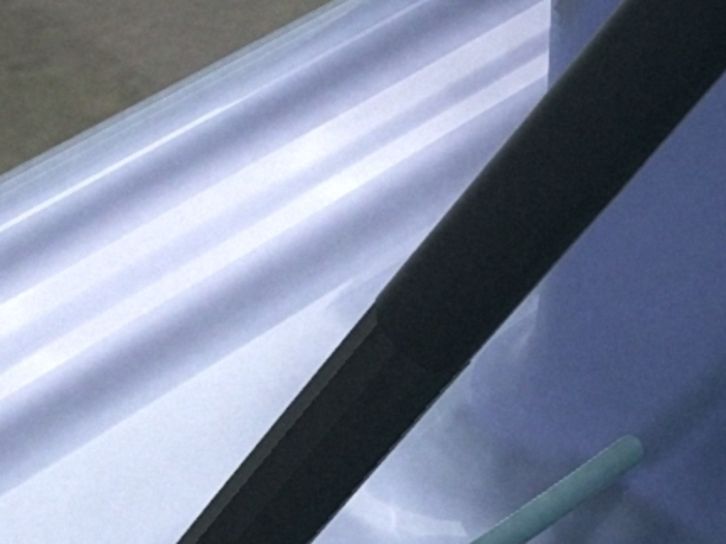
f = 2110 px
camera depth of point [482, 122]: 568mm.
distance point [315, 39] to point [504, 223]: 300mm.
depth of point [334, 137]: 549mm.
point [504, 223] camera depth: 278mm.
